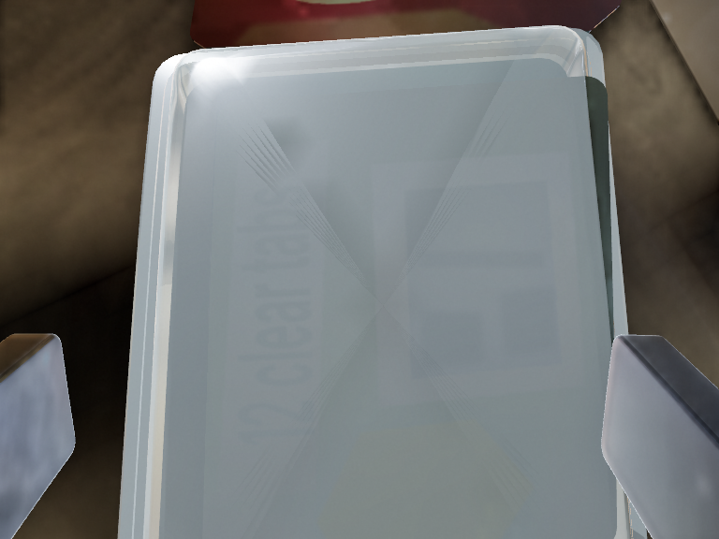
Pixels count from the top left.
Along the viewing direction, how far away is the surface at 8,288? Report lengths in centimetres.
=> 14.5
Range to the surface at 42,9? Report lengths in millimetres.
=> 168
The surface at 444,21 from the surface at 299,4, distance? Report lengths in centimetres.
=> 3.4
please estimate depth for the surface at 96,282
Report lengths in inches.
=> 5.7
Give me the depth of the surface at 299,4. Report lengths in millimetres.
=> 155
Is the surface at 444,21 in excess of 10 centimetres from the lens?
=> Yes.
